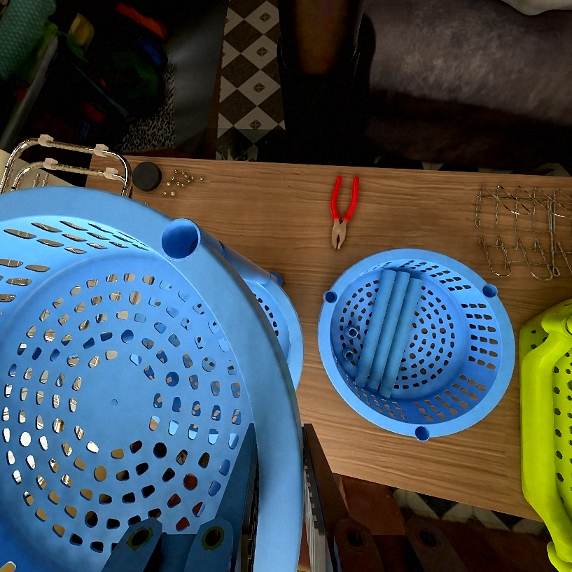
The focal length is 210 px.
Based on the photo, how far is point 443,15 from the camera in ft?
1.666

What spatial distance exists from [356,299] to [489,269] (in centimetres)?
24.6

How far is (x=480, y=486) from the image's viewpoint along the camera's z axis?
0.401 m

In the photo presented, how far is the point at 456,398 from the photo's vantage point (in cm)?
40.7

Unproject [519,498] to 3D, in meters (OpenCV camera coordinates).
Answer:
(0.383, 0.344, 0.397)

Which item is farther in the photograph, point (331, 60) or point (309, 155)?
point (309, 155)

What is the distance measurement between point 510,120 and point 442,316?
716 mm

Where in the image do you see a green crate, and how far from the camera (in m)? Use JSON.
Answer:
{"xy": [535, 487], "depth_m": 0.343}

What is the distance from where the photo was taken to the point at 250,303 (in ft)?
0.333

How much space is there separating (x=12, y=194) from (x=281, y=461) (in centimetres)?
20.4

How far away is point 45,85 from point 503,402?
2147 mm

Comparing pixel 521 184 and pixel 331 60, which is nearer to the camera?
pixel 331 60

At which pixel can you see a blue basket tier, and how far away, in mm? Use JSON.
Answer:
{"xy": [330, 349], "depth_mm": 363}

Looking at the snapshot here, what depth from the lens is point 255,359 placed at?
0.326 feet

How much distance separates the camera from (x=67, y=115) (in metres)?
1.058

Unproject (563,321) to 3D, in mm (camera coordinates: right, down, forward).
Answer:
(375, 43, 309)

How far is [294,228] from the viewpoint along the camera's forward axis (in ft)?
1.439

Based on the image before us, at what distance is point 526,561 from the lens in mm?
922

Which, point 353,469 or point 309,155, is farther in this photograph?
point 309,155
